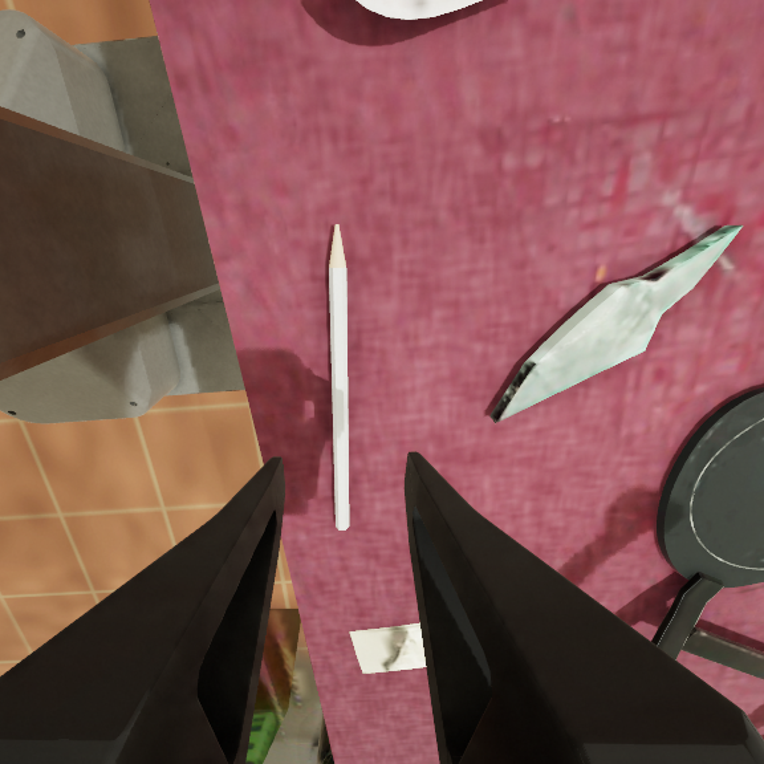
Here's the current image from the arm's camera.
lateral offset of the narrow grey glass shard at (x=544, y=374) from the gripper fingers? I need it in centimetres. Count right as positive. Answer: 7
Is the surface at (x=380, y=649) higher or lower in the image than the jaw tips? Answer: lower
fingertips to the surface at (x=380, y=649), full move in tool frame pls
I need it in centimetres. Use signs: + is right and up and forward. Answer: (2, -15, 2)
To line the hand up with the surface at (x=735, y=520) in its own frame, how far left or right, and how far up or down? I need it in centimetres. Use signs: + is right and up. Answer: (17, -6)
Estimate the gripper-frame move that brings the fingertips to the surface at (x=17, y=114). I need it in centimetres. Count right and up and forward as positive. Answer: (-17, 9, 15)
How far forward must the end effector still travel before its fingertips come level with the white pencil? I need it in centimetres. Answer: 4
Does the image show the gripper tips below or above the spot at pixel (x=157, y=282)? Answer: below
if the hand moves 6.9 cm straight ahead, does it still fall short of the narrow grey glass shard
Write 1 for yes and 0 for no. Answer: 0
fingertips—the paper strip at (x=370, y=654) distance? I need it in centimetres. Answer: 16
